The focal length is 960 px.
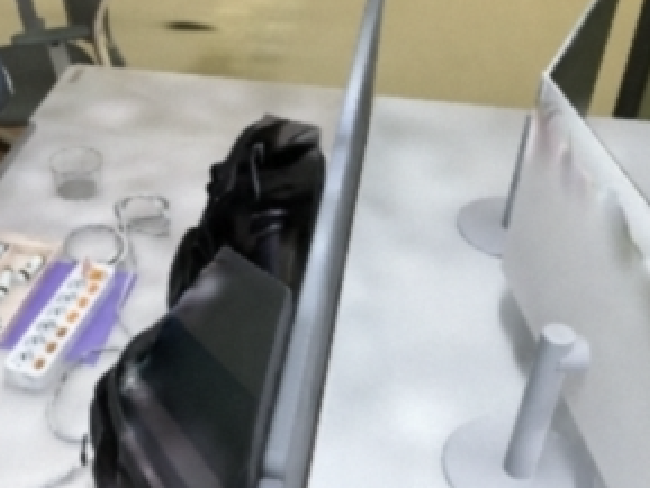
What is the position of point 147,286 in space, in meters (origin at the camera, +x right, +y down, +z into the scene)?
(-0.338, 0.081, 1.787)

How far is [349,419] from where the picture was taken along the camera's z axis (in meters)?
1.561

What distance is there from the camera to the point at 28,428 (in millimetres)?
1473

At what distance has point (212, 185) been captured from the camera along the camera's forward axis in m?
1.600

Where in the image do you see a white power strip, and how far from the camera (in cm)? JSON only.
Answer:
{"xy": [88, 286], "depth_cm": 170.5}

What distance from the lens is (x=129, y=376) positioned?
1.023m

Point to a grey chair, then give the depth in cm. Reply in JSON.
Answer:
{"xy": [88, 21], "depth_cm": 318.2}

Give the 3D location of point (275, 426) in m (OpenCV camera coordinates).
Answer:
(-0.053, 0.189, 0.995)

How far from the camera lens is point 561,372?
135.8cm

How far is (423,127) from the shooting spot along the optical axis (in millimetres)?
2357

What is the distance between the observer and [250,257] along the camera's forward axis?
1.392 m

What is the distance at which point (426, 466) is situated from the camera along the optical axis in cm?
149.8
